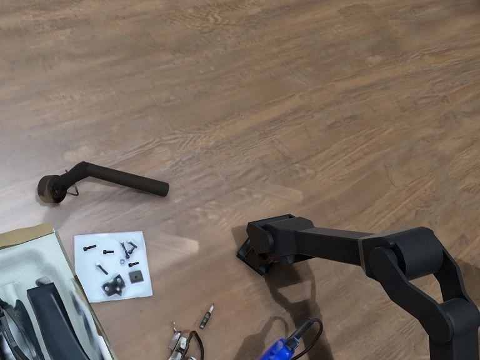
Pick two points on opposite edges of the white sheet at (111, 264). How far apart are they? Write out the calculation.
Real size ≈ 11.7 cm
Endpoints: (108, 233), (115, 300)
Size in pixels = sqrt((115 - 108)^2 + (300 - 233)^2) = 67 px
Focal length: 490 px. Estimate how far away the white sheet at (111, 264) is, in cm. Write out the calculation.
Distance from the camera = focal length * real size / size in pixels = 490 * 11.7 / 67 = 85.6 cm
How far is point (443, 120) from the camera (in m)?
1.31
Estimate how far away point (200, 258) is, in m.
0.87
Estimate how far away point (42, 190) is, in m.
0.77
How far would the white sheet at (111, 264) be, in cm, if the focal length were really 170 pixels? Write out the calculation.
Distance from the camera = focal length * real size / size in pixels = 170 * 11.7 / 67 = 29.7 cm
